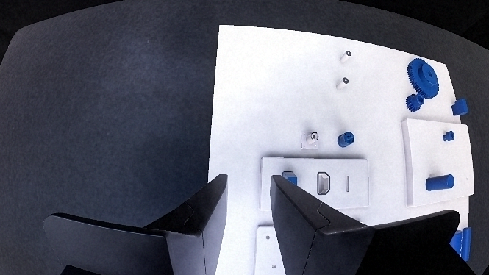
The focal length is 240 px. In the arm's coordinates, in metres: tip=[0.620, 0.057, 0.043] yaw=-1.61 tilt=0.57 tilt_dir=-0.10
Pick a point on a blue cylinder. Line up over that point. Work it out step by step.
Blue cylinder: at (434, 182)
Spot straight below the gripper: (237, 189)
Error right in the picture ≈ 0.225 m
Error up in the picture ≈ -0.007 m (measured in the arm's xy plane; from this camera angle, the point appears above the landing spot)
Picture right, in the arm's axes = (cos(yaw), sin(yaw)) = (cos(-1.61), sin(-1.61)) = (-0.039, -0.999)
Picture up, in the arm's axes = (-sin(yaw), cos(yaw)) = (0.999, -0.039)
Move = error right × picture right + error up × picture up = 0.225 × (-0.039, -0.999) + (-0.007) × (0.999, -0.039) = (-0.016, -0.225) m
New position = tip + move = (0.620, 0.057) + (-0.016, -0.225) = (0.604, -0.168) m
Length of the move = √((-0.016)² + (-0.225)²) = 0.226 m
Lined up before moving (within 0.02 m)? 0.226 ≥ 0.02, so no
